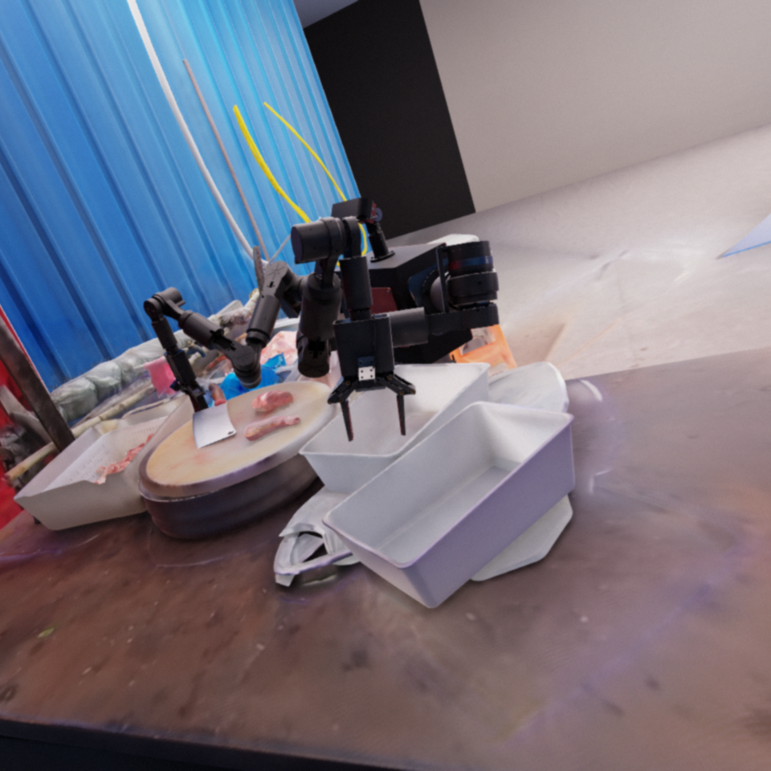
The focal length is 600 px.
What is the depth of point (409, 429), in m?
1.23
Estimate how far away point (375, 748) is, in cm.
61.9
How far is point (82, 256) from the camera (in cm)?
221.0
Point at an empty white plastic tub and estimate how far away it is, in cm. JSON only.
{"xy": [474, 502], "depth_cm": 92.7}
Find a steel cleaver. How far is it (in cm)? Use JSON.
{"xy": [203, 428], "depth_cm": 134.0}
